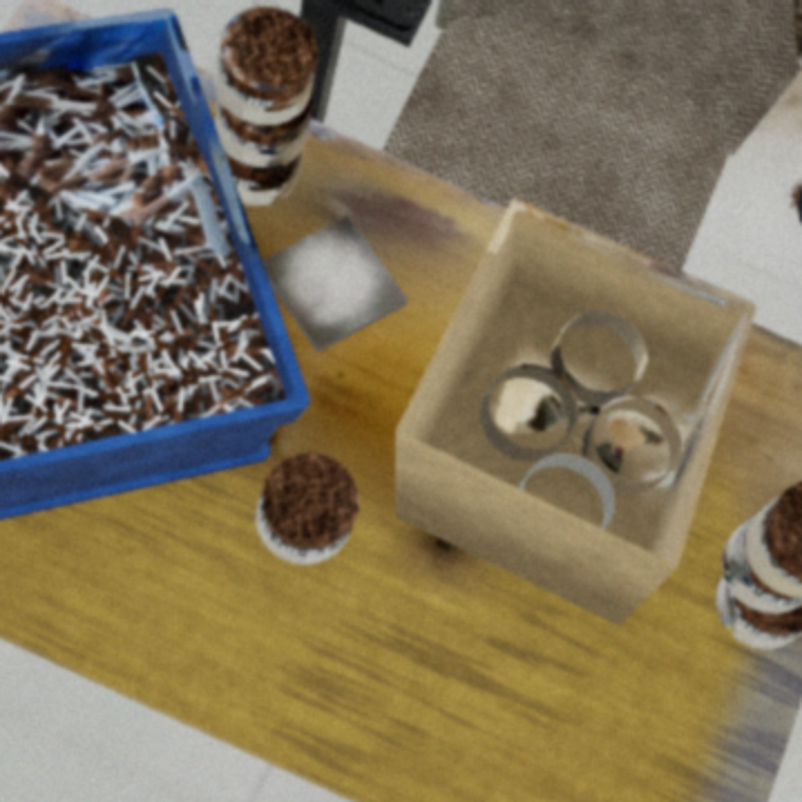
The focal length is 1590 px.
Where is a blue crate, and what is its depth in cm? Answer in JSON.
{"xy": [41, 472], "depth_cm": 132.1}
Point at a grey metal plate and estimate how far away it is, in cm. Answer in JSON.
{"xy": [342, 266], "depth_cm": 153.6}
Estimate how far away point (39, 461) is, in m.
1.302
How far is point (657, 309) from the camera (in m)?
1.467
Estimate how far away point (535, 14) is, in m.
2.098
